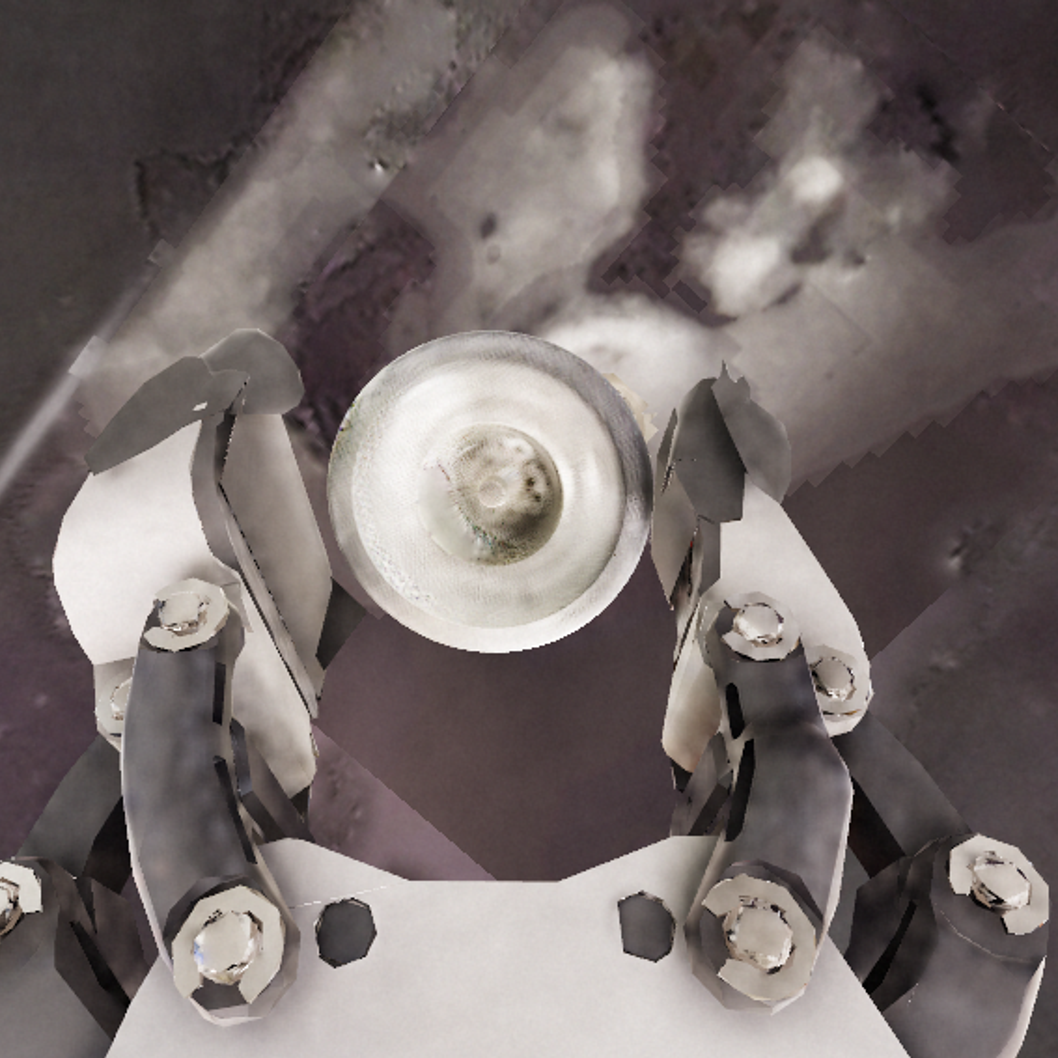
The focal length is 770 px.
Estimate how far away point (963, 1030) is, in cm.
6.6
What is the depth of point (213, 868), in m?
0.064
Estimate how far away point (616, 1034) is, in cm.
6.2
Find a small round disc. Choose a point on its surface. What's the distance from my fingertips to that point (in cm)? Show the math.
Where the fingertips would meet: pixel (485, 416), depth ≈ 13.1 cm
Small round disc: pixel (454, 534), depth ≈ 14.4 cm
Forward = object depth − fingertip depth = 14.4 − 13.1 = 1.3 cm
Right of the fingertips ≈ -0.6 cm
Down from the fingertips ≈ 2.0 cm
Straight-line distance = √(forward² + right² + down²) = √(1.3² + (-0.6)² + 2.0²) = 2.5 cm
